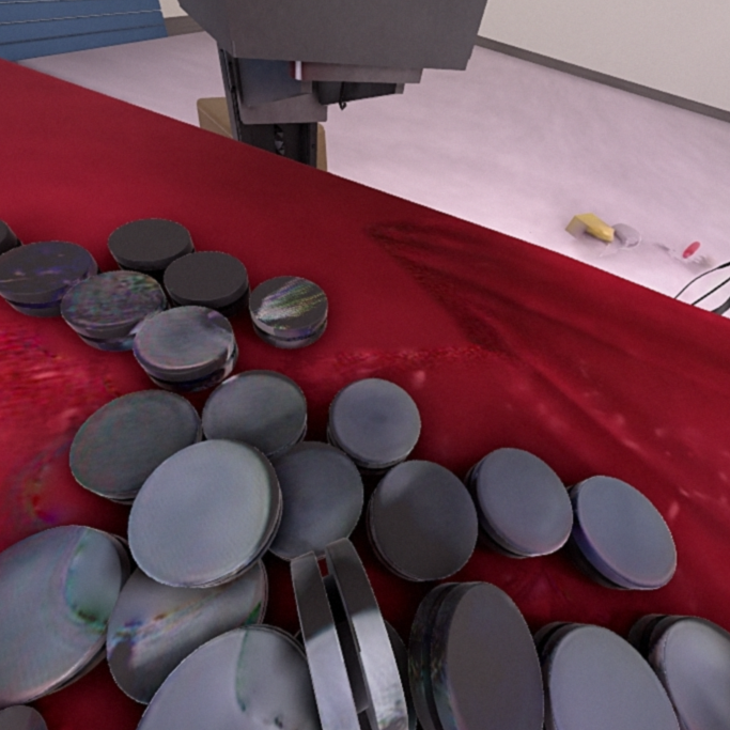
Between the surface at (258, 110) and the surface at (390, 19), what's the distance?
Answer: About 264 millimeters
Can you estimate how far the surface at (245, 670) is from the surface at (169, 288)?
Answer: About 129 millimeters
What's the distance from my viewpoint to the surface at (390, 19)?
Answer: About 293 millimeters
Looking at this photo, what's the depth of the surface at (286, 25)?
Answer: About 261 millimeters
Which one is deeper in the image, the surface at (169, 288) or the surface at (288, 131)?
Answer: The surface at (288, 131)
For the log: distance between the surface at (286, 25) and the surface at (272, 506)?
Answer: About 364 millimeters
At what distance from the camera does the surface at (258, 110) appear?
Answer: About 476 millimeters
